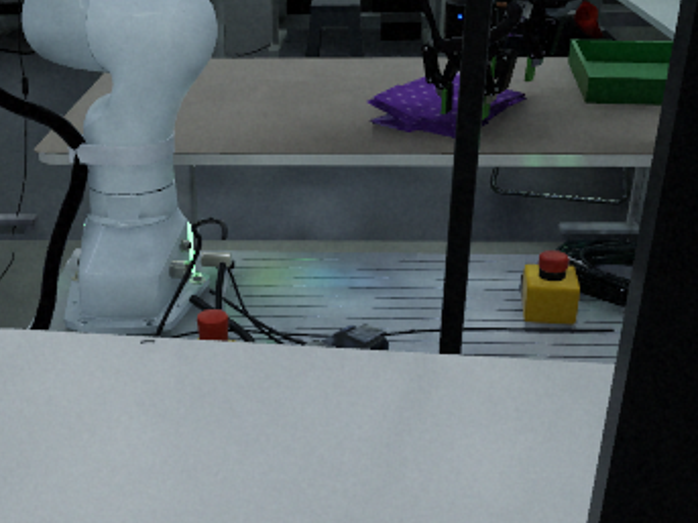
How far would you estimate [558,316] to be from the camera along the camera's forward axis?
1223mm

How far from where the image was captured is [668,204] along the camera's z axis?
0.385 metres

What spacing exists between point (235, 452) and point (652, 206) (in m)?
0.455

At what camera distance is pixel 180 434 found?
780mm

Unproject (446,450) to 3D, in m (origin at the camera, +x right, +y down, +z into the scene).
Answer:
(0.078, 0.152, 0.770)

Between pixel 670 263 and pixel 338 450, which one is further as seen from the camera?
pixel 338 450

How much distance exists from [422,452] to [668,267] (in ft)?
1.333

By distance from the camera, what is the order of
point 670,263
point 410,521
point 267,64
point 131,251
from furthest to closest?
point 267,64 > point 131,251 > point 410,521 > point 670,263

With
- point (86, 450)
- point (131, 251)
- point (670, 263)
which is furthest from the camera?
point (131, 251)

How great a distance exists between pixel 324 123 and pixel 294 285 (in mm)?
335

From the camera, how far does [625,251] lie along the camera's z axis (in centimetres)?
136.6

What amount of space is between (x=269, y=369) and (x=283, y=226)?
2.561 meters

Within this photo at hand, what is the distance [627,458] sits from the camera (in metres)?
0.434

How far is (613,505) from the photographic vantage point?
0.445 meters

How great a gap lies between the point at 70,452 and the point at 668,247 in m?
0.527

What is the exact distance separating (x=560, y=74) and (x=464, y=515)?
1287mm

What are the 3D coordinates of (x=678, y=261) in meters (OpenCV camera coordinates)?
(0.130, 0.001, 0.394)

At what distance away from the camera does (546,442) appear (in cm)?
78.5

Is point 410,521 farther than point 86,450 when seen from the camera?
No

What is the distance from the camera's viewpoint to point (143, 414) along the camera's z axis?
80.6 centimetres

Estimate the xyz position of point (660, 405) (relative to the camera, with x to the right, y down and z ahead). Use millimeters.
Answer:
(134, 63, 422)

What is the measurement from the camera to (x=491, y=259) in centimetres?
141.5
